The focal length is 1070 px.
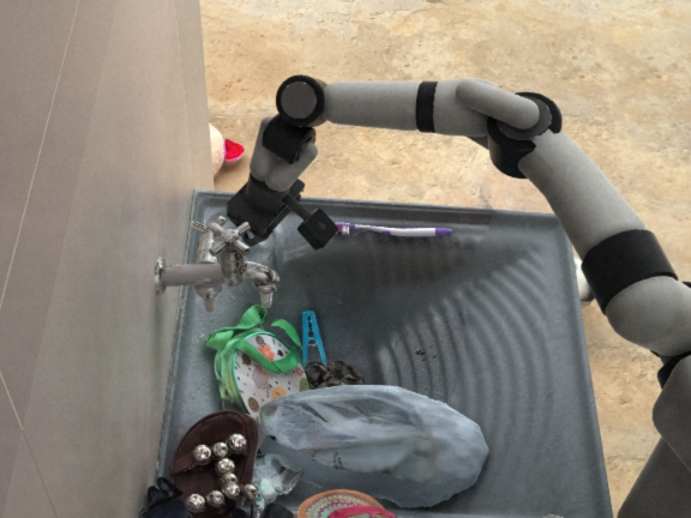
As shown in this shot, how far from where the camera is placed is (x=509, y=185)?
3123mm

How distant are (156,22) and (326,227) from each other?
0.377 meters

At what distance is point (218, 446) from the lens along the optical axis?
53.68 inches

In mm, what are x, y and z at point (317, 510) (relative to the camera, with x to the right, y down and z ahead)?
(-35, 314, 1342)

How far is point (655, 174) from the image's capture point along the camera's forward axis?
3.179m

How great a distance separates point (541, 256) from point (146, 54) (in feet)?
2.370

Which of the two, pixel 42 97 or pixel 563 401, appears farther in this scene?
pixel 563 401

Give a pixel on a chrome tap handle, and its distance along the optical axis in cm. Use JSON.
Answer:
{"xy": [229, 239], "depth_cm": 124.5}

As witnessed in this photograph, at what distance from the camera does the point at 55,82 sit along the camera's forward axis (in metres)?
0.771

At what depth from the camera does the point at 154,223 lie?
126.4cm

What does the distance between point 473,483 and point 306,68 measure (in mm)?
2184

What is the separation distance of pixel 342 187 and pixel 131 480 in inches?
78.06

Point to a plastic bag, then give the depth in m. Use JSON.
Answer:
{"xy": [400, 427], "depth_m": 1.439}

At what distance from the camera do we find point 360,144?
3205 mm

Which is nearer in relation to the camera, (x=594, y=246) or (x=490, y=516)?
(x=594, y=246)

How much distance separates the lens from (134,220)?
1129mm

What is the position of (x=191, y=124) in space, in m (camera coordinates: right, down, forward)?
(-0.229, -0.200, 1.592)

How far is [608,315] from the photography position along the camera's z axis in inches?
45.33
